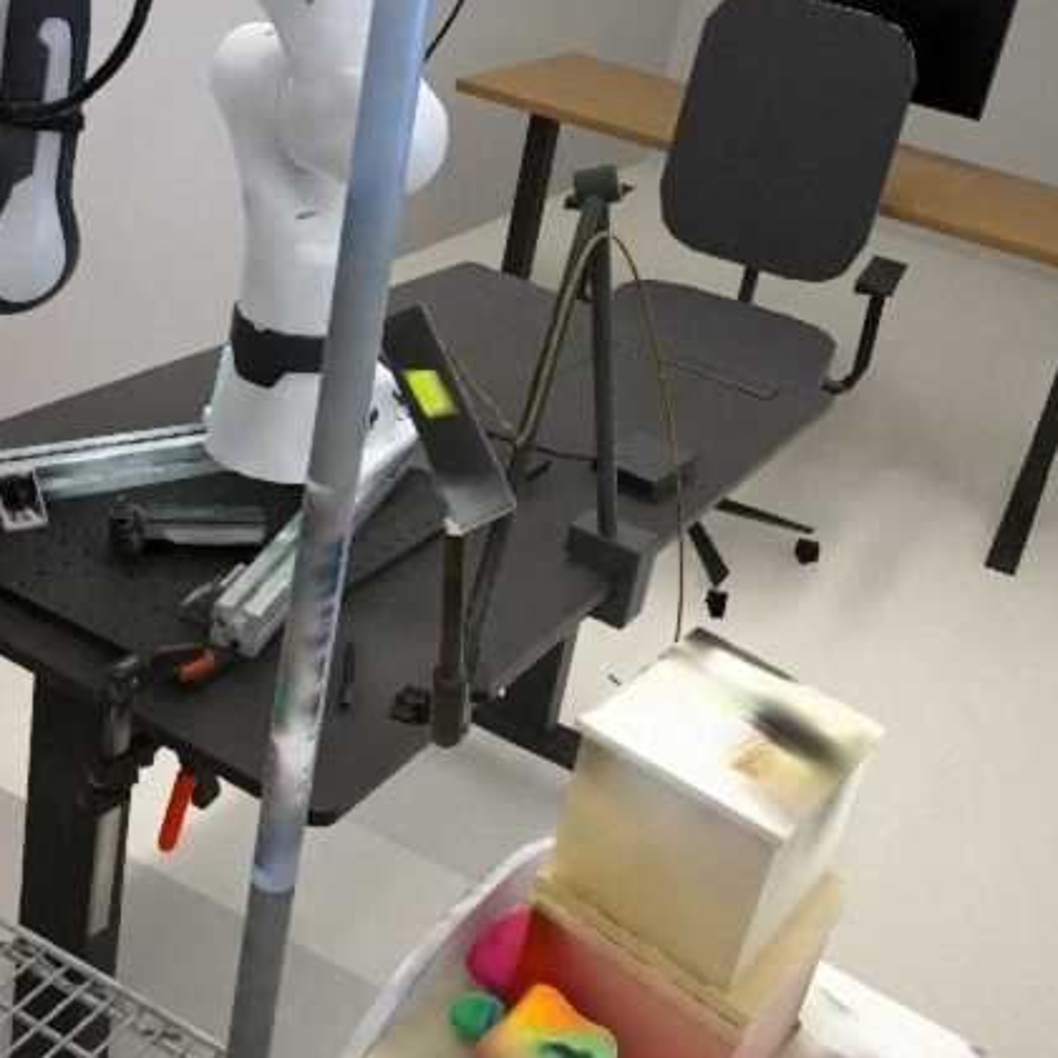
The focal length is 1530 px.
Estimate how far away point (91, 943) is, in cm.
139.7
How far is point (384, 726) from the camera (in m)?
1.20
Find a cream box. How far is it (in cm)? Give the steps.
Position in the image: (658, 837)
Opposite edges: (619, 944), (800, 680)
Apparent size = √((800 - 619)² + (944 - 680)²) = 320 px
Actual size ≈ 16.5 cm
Depth = focal length · actual size / apparent size = 1530 · 16.5 / 320 = 78.9 cm
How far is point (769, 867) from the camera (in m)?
0.70
